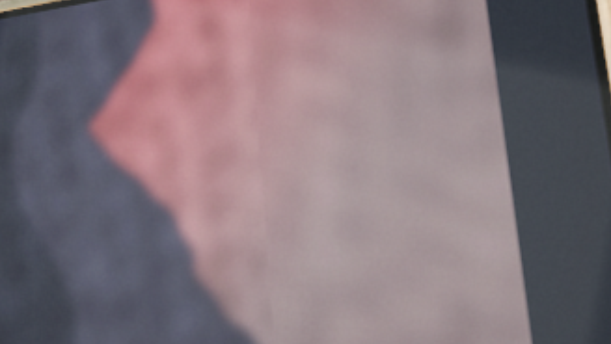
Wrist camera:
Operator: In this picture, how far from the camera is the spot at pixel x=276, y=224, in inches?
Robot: 7.7
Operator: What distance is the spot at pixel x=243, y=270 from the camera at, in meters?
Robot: 0.194
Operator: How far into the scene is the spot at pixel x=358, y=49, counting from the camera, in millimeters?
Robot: 201
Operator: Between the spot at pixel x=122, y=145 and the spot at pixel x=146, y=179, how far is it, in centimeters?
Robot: 0.7
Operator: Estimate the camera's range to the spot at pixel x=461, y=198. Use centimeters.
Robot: 19.0
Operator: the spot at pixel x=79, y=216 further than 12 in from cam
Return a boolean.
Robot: false
